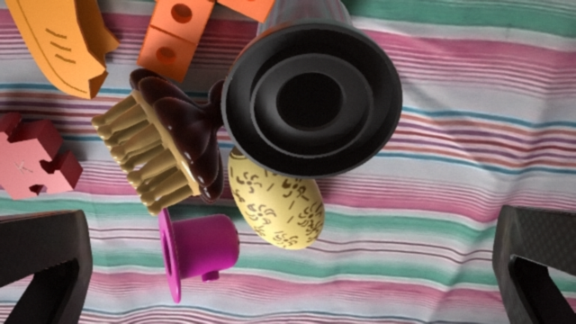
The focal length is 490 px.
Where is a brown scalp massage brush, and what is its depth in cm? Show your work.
Location: (185, 170)
Endpoints: (155, 214), (159, 74)
Span in the image = √((159 - 155)² + (214 - 74)²) = 140 px
Physical span ≈ 5.9 cm
Depth = focal length × physical span / span in the image = 490 × 5.9 / 140 = 20.6 cm
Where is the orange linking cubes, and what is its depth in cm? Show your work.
Location: (175, 56)
Endpoints: (150, 22), (198, 41)
Span in the image = √((198 - 150)² + (41 - 22)²) = 52 px
Physical span ≈ 2.0 cm
Depth = focal length × physical span / span in the image = 490 × 2.0 / 52 = 18.8 cm
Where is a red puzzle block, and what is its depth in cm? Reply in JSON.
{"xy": [20, 150], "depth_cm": 24.2}
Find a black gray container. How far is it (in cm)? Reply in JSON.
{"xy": [301, 114], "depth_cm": 18.3}
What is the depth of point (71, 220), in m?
0.09
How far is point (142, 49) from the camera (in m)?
0.20
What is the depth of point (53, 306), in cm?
8.6
